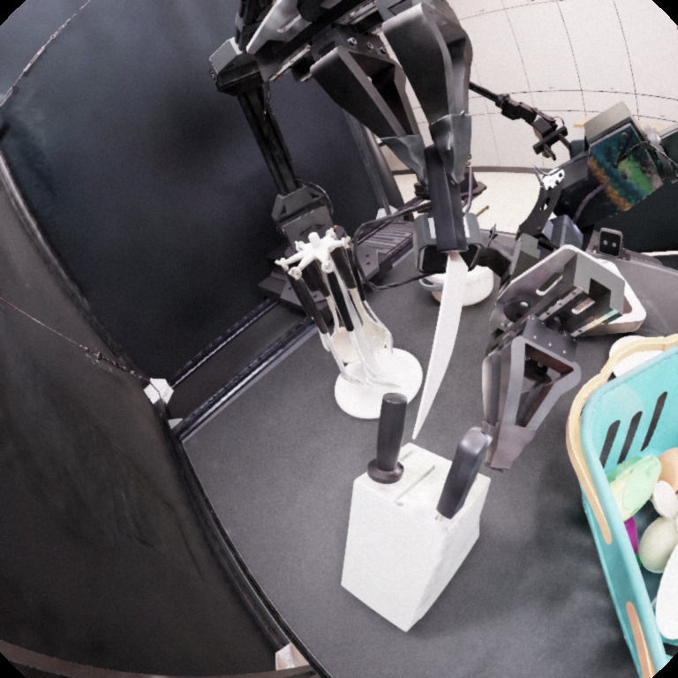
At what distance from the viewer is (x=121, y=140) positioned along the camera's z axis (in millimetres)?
408

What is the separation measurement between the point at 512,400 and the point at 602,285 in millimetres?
83

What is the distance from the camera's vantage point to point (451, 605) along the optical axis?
0.192 meters

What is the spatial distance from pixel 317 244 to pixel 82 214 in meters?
0.474

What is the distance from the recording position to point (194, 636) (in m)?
0.137

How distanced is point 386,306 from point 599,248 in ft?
1.402

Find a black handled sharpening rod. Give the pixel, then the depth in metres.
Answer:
[389,419], 0.173 metres

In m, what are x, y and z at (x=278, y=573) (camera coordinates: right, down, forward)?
(-0.063, 0.244, 0.265)

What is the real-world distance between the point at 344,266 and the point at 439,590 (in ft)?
1.081

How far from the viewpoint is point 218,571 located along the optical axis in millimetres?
267

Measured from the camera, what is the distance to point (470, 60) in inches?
3.87

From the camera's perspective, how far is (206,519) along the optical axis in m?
0.328

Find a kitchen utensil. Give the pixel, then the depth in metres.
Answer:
(350, 257), 0.300 metres

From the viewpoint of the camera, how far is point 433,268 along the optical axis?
0.232m

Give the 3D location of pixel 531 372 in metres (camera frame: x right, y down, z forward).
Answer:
(0.136, 0.024, 0.196)

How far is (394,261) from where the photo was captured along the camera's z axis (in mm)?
667

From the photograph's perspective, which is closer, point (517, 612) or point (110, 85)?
point (517, 612)

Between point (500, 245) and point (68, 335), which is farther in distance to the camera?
point (68, 335)

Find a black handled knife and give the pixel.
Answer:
[448,209]

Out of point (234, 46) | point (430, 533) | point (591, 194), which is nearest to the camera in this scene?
point (430, 533)
